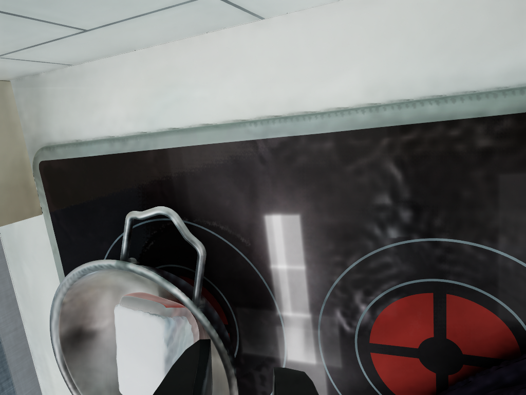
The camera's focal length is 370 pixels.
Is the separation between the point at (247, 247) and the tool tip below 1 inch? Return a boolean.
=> false
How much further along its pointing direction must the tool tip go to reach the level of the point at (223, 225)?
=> around 1.1 inches
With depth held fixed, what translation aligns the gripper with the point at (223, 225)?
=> left by 0.4 inches and up by 2.0 inches
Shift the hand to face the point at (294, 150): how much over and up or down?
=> right by 0.8 inches and up by 3.4 inches
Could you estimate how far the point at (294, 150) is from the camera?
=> around 5.5 inches
